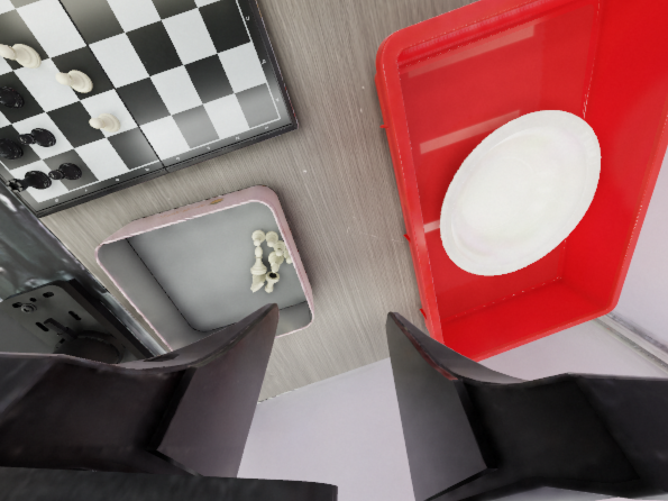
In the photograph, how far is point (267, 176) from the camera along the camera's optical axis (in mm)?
294

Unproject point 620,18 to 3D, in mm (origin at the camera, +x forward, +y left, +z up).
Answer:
(251, -297, 240)

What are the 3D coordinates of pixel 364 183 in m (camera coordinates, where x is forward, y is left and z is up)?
(0.315, -0.039, 0.085)

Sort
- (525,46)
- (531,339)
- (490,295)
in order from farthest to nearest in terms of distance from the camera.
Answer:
(490,295), (531,339), (525,46)

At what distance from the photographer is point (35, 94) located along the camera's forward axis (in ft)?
0.709

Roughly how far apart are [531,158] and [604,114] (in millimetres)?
84

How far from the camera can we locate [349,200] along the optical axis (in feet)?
1.059

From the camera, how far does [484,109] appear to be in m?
0.291

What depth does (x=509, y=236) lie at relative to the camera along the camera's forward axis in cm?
37.2

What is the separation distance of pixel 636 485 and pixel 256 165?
311mm

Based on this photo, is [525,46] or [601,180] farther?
[601,180]

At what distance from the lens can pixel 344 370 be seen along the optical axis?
47.8 cm

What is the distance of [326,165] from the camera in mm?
298

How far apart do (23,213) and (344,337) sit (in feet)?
1.414

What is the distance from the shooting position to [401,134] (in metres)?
0.219

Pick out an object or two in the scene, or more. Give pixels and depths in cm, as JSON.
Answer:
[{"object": "white chess pawn", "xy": [72, 79], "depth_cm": 20.3}, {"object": "white plate", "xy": [524, 166], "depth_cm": 33.3}]

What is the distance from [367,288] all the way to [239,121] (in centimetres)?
27.9
